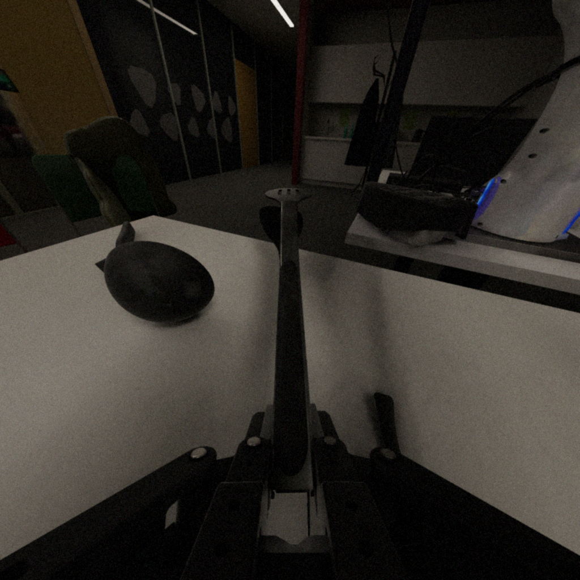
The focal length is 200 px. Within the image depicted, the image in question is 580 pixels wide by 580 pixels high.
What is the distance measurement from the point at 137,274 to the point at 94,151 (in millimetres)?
1212

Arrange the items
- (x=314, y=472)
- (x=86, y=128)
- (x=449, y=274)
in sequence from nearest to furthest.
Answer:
(x=314, y=472) → (x=449, y=274) → (x=86, y=128)

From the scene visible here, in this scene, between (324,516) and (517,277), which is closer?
(324,516)

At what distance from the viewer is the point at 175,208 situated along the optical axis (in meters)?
1.30

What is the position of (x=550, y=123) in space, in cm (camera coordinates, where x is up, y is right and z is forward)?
(26.4, 41.3, 31.7)

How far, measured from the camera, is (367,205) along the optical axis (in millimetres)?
440

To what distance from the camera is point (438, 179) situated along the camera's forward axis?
812 mm

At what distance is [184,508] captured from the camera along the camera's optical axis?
0.06 m

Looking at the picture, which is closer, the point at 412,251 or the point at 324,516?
the point at 324,516

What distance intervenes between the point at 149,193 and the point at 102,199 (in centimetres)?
24.5

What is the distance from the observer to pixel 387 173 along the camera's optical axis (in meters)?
1.17

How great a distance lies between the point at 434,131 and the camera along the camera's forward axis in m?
0.84

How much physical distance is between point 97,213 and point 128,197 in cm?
16.5

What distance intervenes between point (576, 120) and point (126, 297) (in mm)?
623

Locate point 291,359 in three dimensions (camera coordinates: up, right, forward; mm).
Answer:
(-35, 1, 101)

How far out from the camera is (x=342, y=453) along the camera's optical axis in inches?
2.76

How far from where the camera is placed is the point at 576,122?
29.5cm
